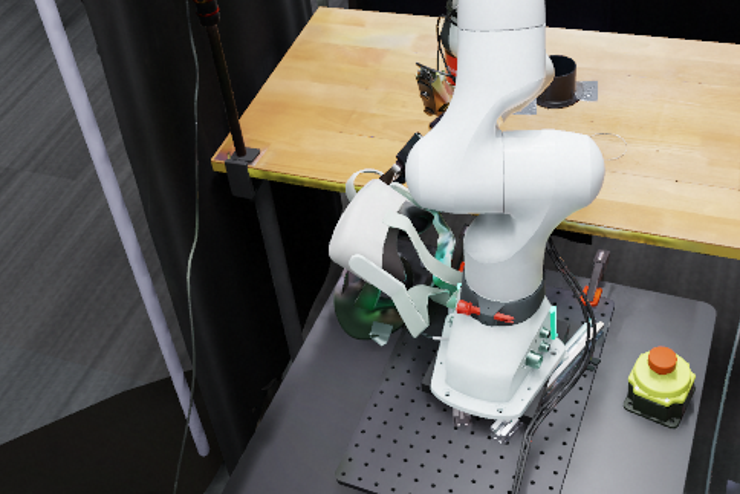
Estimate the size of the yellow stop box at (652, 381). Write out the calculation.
Real size ≈ 8.9 cm
Endpoints: (631, 371), (690, 399)
Size in the image = √((690 - 631)² + (399 - 371)²) = 65 px
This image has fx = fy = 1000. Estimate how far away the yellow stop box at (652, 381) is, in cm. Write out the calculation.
Distance = focal length × real size / size in the image = 1000 × 8.9 / 65 = 136.9 cm
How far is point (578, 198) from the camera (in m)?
1.27
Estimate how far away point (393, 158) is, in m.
1.95
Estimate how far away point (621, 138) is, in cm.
188.6
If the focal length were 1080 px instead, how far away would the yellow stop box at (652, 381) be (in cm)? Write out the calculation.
Distance = focal length × real size / size in the image = 1080 × 8.9 / 65 = 147.9 cm
